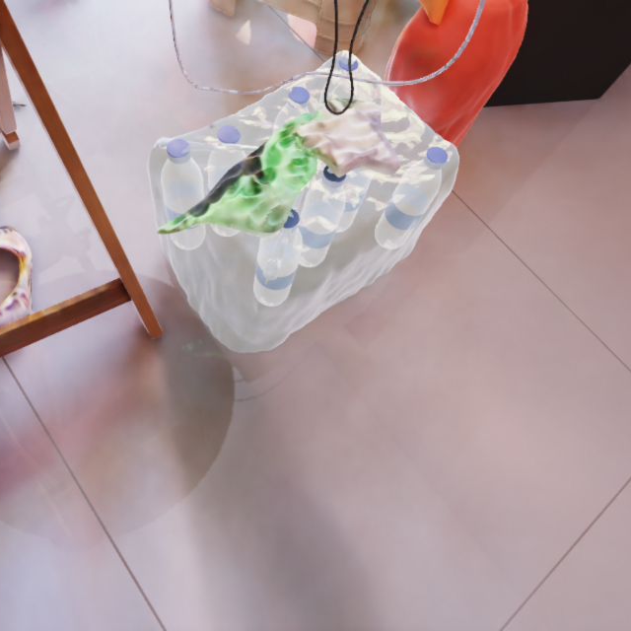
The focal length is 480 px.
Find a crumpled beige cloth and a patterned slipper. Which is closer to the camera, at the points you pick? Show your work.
Crumpled beige cloth: pixel (342, 140), depth ≈ 57.1 cm
Patterned slipper: pixel (7, 264), depth ≈ 70.0 cm
Depths: 57.1 < 70.0
Closer to the camera: crumpled beige cloth
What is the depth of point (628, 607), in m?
0.627
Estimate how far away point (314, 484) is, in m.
0.638
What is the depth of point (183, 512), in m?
0.606
